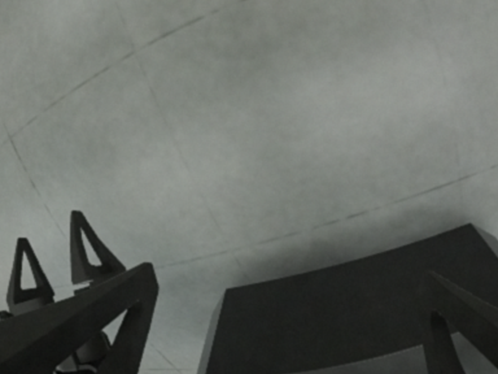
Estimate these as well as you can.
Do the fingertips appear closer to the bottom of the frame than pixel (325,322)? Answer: no
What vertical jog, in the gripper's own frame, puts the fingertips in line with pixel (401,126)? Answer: down 4.6 centimeters
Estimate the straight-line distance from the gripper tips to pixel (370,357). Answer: around 33.7 centimeters
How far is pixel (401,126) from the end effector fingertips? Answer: around 42.7 centimeters
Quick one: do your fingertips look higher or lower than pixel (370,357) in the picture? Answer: higher
